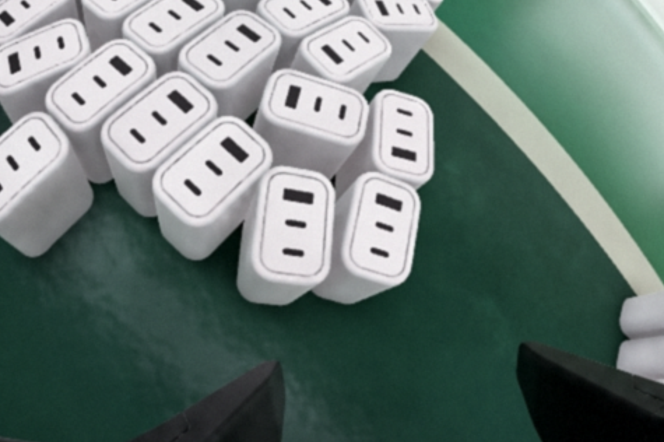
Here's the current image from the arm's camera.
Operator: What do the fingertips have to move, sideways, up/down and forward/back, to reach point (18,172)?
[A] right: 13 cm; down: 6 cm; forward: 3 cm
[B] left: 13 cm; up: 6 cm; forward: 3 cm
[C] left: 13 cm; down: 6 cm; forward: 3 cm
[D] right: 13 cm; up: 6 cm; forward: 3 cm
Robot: [B]
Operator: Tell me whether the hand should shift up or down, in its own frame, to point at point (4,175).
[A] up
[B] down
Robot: [A]
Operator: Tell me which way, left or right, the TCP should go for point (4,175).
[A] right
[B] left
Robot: [B]
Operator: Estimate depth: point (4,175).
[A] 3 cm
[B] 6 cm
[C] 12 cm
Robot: [C]
